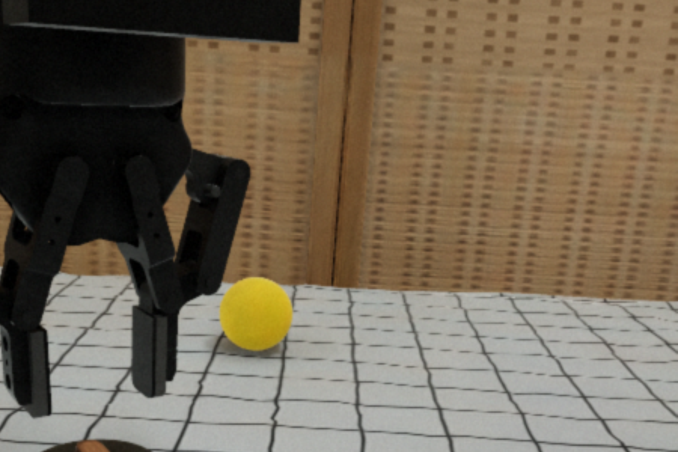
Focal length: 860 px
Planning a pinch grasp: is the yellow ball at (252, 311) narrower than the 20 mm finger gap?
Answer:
no
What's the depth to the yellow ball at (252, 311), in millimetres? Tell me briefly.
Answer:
About 566 mm.
